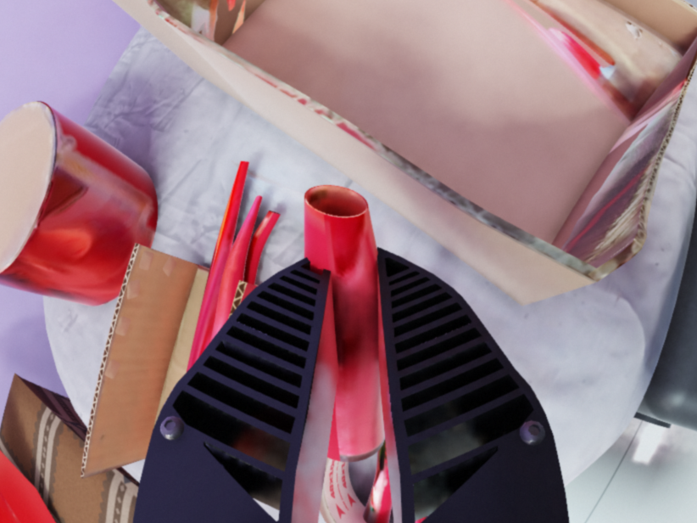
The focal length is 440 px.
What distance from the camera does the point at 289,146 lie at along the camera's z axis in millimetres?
306

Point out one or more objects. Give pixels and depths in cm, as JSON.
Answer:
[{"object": "large cardboard box", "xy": [490, 126], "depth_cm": 26.4}, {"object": "red cylinder", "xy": [80, 238], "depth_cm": 26.4}]

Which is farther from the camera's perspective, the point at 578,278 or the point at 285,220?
the point at 285,220

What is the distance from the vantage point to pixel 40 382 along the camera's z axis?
0.496m

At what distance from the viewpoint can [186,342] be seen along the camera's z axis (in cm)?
29.5

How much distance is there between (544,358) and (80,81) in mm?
496

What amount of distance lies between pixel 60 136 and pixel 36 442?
30.4 cm

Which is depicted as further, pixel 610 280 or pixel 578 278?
pixel 610 280

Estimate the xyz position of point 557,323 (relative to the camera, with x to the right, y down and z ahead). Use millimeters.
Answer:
(118, 35, 232)

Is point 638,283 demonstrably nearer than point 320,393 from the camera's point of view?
No

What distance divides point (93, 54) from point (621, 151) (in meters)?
0.491

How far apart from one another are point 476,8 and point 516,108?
0.306 feet

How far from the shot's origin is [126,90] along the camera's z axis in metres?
0.377

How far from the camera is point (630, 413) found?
0.216 meters

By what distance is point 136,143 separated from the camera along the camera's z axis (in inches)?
14.00

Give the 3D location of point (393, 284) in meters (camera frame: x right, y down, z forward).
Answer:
(0.008, 0.004, 0.081)

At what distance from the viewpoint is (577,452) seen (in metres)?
0.217

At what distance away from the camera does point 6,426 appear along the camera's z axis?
360mm
